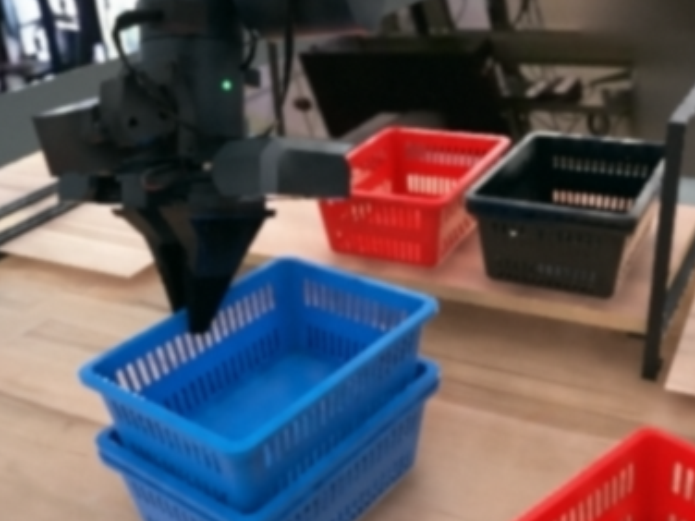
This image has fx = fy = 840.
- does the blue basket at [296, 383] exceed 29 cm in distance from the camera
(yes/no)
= Yes
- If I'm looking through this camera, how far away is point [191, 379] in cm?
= 46.4
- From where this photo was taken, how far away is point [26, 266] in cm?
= 79.6
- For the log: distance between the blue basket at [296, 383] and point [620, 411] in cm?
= 20.9
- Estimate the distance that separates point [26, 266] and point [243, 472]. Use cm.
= 51.1
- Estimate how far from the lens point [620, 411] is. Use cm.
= 53.6
